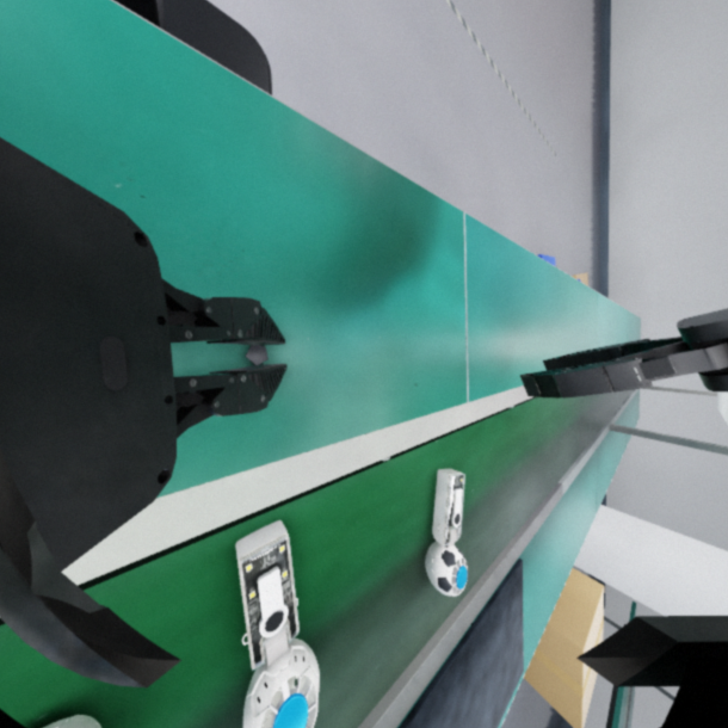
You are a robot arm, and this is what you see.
which one closer to camera, the electronic gadget at pixel (x=440, y=563) or the point at (x=201, y=659)? point at (x=201, y=659)
which one closer to camera, the point at (x=424, y=334) or the point at (x=6, y=196)? point at (x=6, y=196)
which one closer to camera, the point at (x=555, y=486) or the point at (x=122, y=119)? point at (x=122, y=119)
which one closer to camera, the point at (x=370, y=556) or the point at (x=90, y=449)? point at (x=90, y=449)
